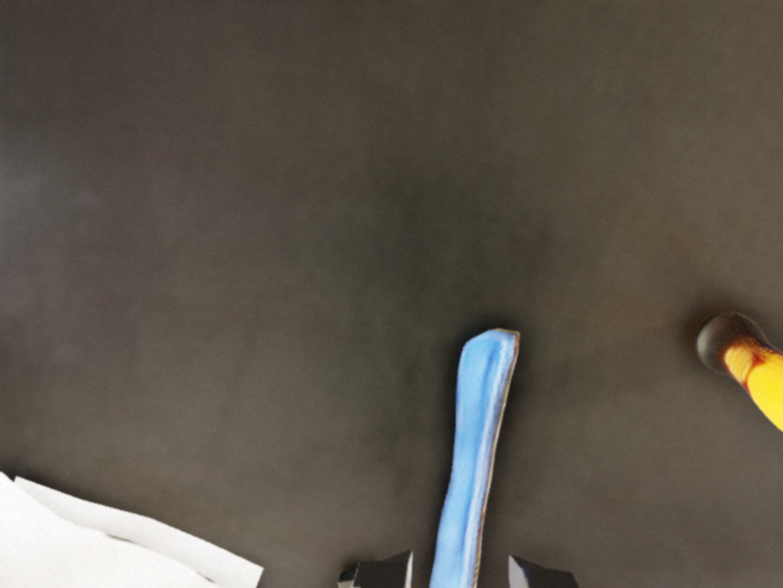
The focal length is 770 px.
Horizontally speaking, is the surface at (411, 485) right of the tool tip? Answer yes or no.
No.

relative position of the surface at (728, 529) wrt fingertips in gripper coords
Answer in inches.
3.1 inches right, 0.3 inches up and 0.3 inches forward.

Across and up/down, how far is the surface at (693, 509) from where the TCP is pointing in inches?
2.7 inches right and 0.6 inches up.

